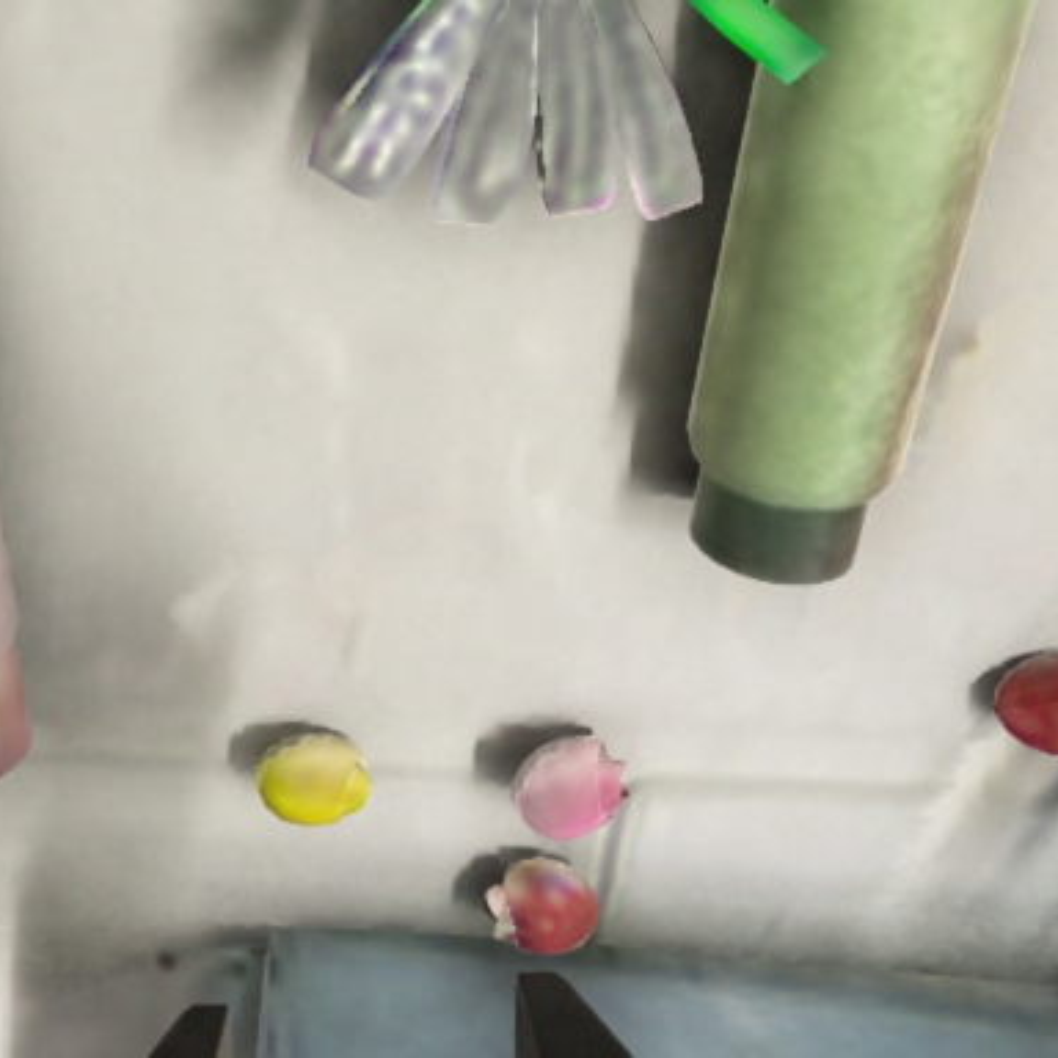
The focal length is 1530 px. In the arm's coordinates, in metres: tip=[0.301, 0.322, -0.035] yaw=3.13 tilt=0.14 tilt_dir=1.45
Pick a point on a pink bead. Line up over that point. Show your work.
Pink bead: at (582, 786)
Where the gripper would land: (373, 732)
Error right in the picture ~ 0.019 m
Error up in the picture ~ -0.001 m
Picture right, in the arm's axes = (cos(yaw), sin(yaw)) = (cos(3.13), sin(3.13)) = (-1.000, 0.012)
Picture up, in the arm's axes = (-sin(yaw), cos(yaw)) = (-0.012, -1.000)
Move = error right * picture right + error up * picture up = 0.019 * (-1.000, 0.012) + (-0.001) * (-0.012, -1.000) = (-0.019, 0.001) m
Target = tip + move = (0.301, 0.322) + (-0.019, 0.001) = (0.282, 0.323) m
Length of the move = sqrt((-0.019)**2 + 0.001**2) = 0.019 m
Lined up before moving (within 0.02 m)? 0.019 < 0.02, so yes
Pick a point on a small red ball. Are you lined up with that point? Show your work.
Small red ball: at (549, 888)
Where the gripper would land: (373, 732)
Error right in the picture ~ 0.017 m
Error up in the picture ~ -0.016 m
Picture right, in the arm's axes = (cos(yaw), sin(yaw)) = (cos(3.13), sin(3.13)) = (-1.000, 0.012)
Picture up, in the arm's axes = (-sin(yaw), cos(yaw)) = (-0.012, -1.000)
Move = error right * picture right + error up * picture up = 0.017 * (-1.000, 0.012) + (-0.016) * (-0.012, -1.000) = (-0.017, 0.016) m
Target = tip + move = (0.301, 0.322) + (-0.017, 0.016) = (0.284, 0.338) m
Length of the move = sqrt((-0.017)**2 + 0.016**2) = 0.023 m
Lined up (within 0.02 m)? 0.023 >= 0.02, so no
